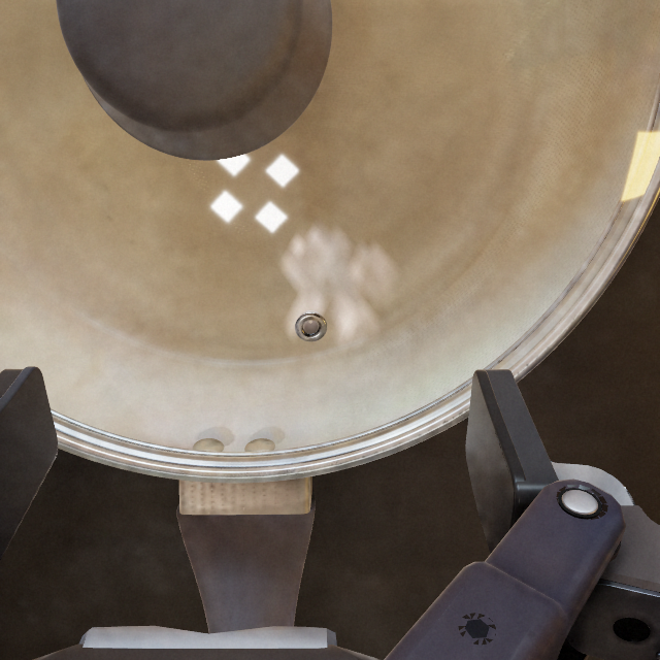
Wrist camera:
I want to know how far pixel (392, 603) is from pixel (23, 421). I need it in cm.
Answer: 24 centimeters.
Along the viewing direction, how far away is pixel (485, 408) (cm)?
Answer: 12 centimeters.
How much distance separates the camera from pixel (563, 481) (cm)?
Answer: 10 centimeters.
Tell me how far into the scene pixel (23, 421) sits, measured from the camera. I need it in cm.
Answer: 13 centimeters.
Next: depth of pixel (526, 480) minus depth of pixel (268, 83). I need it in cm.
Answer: -5 centimeters.
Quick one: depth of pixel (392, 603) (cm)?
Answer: 32 centimeters.
